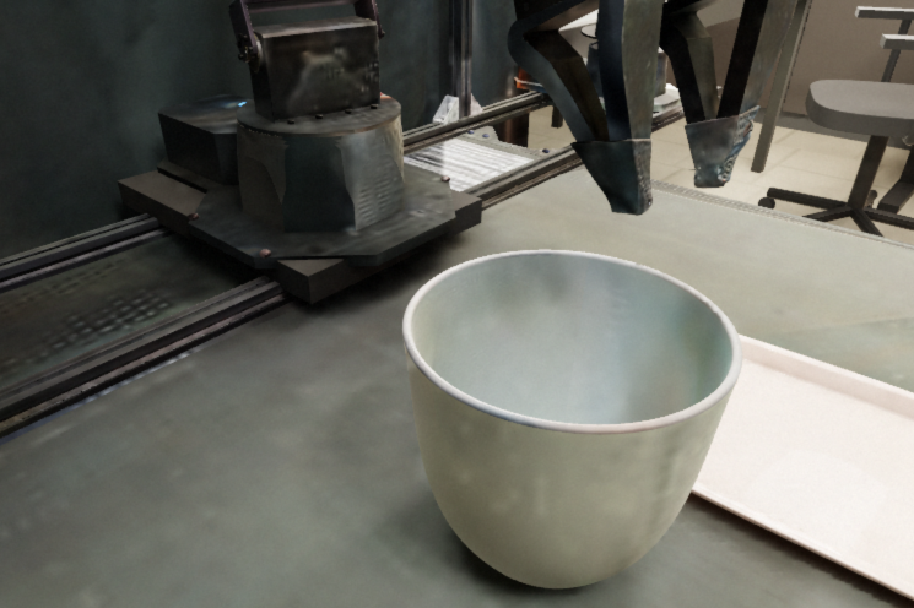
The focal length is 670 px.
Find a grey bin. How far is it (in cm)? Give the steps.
Position in the image: (623, 418)
Edge pixels: (483, 561), (607, 256)
Apparent size = sqrt((607 - 483)**2 + (561 - 256)**2) = 329 px
Physical size ~ 14.2 cm
Depth = focal length * physical size / apparent size = 670 * 14.2 / 329 = 28.9 cm
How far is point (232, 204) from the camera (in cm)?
54.0
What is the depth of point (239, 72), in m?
0.67
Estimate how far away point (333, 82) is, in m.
0.49
